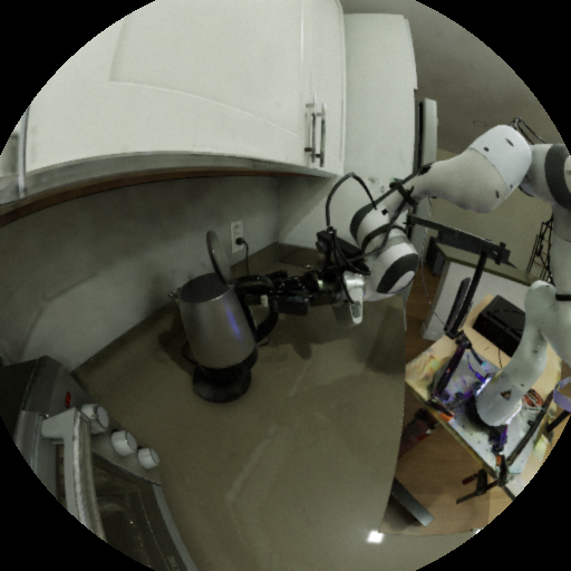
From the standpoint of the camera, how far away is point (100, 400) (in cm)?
33.1

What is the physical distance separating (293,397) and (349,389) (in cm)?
13.0

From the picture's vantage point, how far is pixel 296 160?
34.7 cm

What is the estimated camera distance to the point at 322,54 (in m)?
0.342

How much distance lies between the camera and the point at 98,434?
140 millimetres

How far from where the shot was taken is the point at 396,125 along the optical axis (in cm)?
61.0

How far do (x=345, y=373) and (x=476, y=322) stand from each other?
31.87 inches

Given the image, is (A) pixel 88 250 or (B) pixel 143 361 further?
(B) pixel 143 361

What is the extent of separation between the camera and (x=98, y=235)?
0.313 metres

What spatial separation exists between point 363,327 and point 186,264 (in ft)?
1.862

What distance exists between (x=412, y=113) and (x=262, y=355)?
102.4 centimetres

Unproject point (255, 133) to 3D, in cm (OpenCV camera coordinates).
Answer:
(-3.7, -19.2, 22.4)

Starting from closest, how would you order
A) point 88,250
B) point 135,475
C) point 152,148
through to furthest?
point 152,148
point 135,475
point 88,250

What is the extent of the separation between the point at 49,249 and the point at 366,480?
695 millimetres

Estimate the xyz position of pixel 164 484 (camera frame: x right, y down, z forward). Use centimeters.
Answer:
(-21.0, 34.5, 21.7)

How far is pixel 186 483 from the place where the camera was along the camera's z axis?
0.231 meters

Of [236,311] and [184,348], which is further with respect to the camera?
[184,348]

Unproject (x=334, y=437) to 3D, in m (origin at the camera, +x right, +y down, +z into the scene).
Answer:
(0.093, 0.292, 0.336)

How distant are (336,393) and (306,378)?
0.261 feet

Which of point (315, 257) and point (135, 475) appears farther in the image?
point (315, 257)

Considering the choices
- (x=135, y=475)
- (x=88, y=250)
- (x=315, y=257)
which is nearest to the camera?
(x=135, y=475)

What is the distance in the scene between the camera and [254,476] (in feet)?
0.865

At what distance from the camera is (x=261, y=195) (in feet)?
2.775
